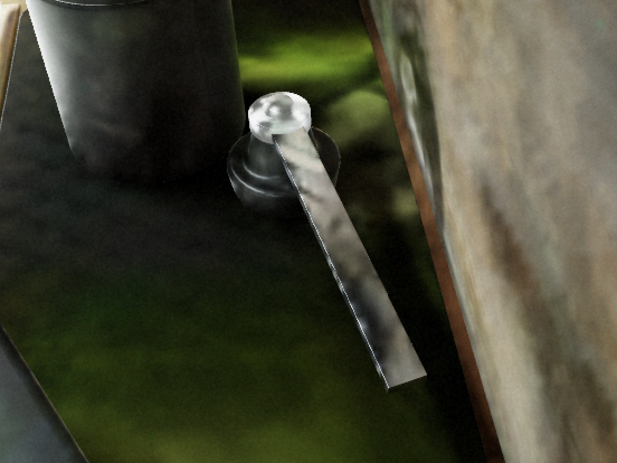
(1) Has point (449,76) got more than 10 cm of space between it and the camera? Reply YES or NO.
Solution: YES.
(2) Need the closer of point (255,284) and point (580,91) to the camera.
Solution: The closer one is point (580,91).
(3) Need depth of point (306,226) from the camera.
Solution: Close to 19.6 cm.
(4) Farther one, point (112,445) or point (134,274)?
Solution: point (134,274)
